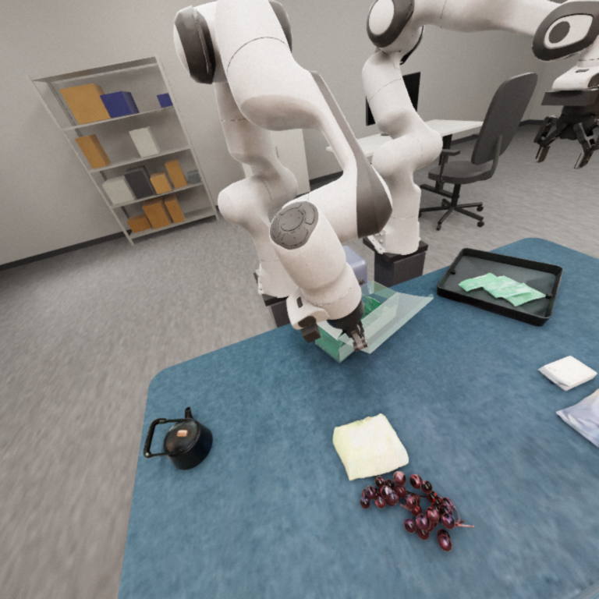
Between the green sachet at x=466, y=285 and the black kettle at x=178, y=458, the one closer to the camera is the black kettle.
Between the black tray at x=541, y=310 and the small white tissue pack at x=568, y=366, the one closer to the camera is the small white tissue pack.
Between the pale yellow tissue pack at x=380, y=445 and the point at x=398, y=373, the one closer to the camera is the pale yellow tissue pack at x=380, y=445.
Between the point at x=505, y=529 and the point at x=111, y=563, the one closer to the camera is the point at x=505, y=529.
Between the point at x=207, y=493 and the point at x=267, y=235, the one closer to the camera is the point at x=207, y=493.
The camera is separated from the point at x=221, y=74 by 49.2 centimeters.
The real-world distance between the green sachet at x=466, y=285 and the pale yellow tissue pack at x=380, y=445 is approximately 58.9 centimeters.
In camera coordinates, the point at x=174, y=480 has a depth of 53.8 centimeters.
